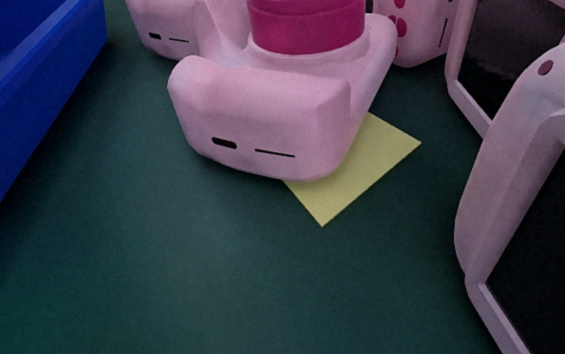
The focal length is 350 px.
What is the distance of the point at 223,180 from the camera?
0.11 meters

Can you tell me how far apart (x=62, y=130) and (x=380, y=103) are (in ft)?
0.39

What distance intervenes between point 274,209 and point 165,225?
0.098 feet

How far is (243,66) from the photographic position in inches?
4.29

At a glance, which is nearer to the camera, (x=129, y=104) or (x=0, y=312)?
(x=0, y=312)

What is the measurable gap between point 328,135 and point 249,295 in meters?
0.04

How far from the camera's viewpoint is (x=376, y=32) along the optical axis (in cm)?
11.8

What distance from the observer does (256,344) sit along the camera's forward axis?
0.07 metres

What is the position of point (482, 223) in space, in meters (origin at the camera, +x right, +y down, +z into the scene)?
(0.036, 0.008, 0.062)

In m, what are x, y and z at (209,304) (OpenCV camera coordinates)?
(-0.016, 0.028, 0.078)

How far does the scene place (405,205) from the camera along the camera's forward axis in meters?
0.09

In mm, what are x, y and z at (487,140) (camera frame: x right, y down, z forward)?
(35, -6, 60)

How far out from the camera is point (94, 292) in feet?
0.27

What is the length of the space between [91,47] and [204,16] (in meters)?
0.09

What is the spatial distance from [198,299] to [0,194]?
75 millimetres

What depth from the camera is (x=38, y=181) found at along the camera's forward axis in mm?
115

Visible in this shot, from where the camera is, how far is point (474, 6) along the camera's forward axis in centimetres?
10.2

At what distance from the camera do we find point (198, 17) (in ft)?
0.37

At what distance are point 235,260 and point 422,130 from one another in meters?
0.07

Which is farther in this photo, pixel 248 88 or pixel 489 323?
pixel 248 88

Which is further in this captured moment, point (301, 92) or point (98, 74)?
point (98, 74)

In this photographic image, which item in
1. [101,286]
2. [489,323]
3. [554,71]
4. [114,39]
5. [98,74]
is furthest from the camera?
[114,39]

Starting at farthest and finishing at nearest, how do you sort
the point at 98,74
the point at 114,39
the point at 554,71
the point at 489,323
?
the point at 114,39 > the point at 98,74 > the point at 489,323 > the point at 554,71
